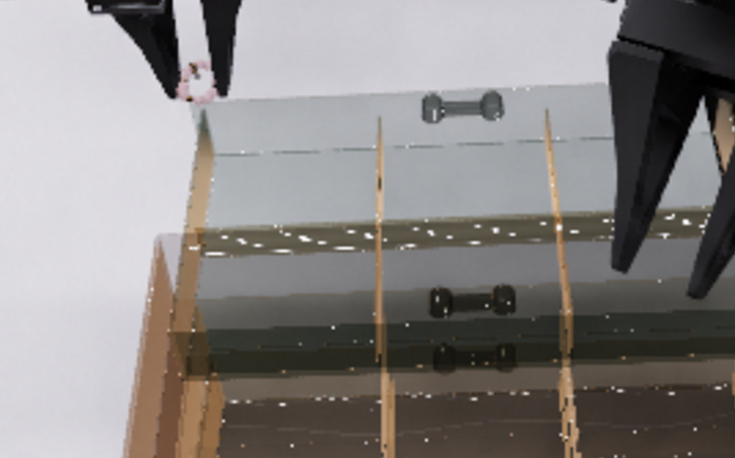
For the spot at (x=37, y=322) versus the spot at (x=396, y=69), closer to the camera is the spot at (x=37, y=322).
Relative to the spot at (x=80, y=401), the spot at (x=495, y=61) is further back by 151 mm.
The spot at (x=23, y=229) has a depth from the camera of 698 mm.
